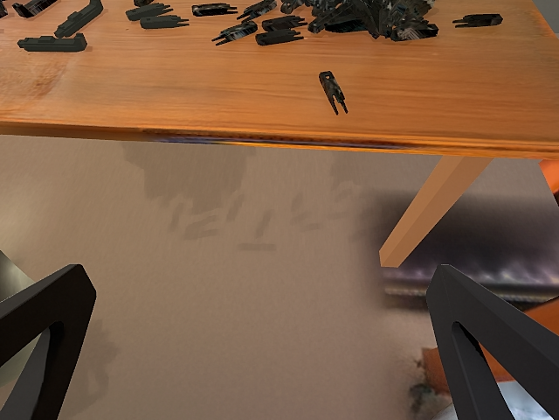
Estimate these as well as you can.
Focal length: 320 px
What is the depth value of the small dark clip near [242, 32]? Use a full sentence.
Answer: The distance from the camera to the small dark clip near [242, 32] is 38.7 centimeters.
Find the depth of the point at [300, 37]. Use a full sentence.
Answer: Measured from the camera, the point at [300, 37] is 38.9 centimeters away.
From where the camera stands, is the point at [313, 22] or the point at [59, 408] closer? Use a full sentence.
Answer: Comparing how far the point at [313, 22] and the point at [59, 408] are from the camera, the nearer is the point at [59, 408].
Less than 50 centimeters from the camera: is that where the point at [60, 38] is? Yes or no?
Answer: Yes
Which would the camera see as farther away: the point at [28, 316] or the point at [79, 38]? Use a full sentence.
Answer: Between the point at [28, 316] and the point at [79, 38], the more distant from the lens is the point at [79, 38].
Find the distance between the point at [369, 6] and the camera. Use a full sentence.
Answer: From the lens, the point at [369, 6] is about 40.1 centimeters away.
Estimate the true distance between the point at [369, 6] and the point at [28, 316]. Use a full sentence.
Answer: The point at [28, 316] lies at a distance from the point at [369, 6] of about 46.2 centimeters.
